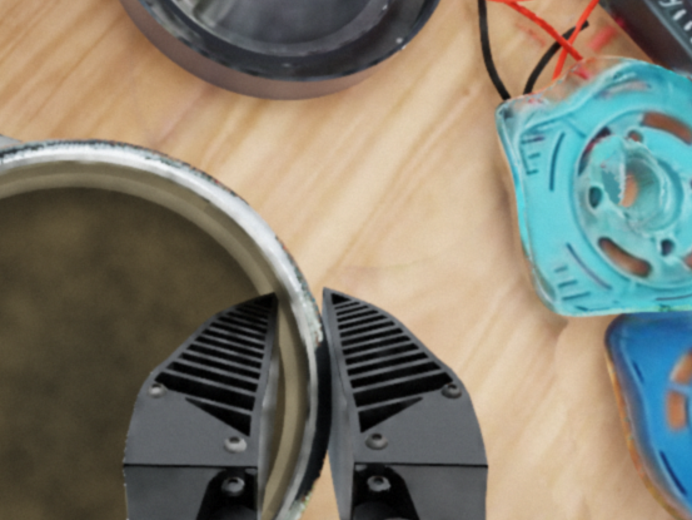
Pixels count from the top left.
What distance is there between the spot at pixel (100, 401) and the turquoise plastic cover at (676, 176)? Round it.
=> roughly 28cm
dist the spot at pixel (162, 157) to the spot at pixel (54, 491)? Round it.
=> About 18cm.
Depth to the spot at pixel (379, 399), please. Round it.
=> Roughly 16cm.
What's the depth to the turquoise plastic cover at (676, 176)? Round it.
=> Roughly 41cm from the viewpoint.
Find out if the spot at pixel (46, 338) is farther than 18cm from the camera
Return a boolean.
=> true
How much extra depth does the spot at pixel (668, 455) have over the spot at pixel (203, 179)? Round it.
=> The spot at pixel (668, 455) sits 20cm further back.
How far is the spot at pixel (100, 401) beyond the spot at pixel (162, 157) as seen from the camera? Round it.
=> Around 14cm deeper.
